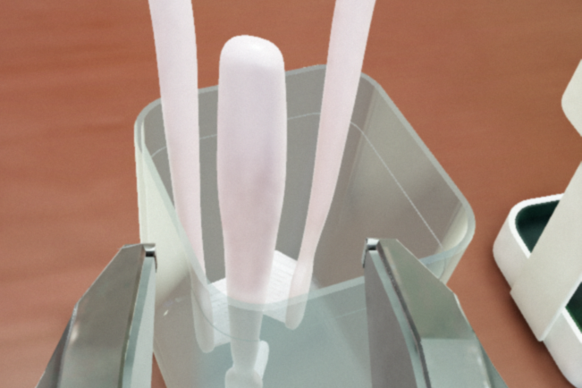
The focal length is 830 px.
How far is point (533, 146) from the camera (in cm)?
38.0
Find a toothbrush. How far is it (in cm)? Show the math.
Location: (254, 186)
Edge pixels: (217, 169), (286, 169)
Size in the image = 286 - 217 = 69 px
Real size: about 1.2 cm
Distance from the camera = focal length * real size / size in the image = 830 * 1.2 / 69 = 14.4 cm
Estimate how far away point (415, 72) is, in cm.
40.8
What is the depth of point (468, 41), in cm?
42.9
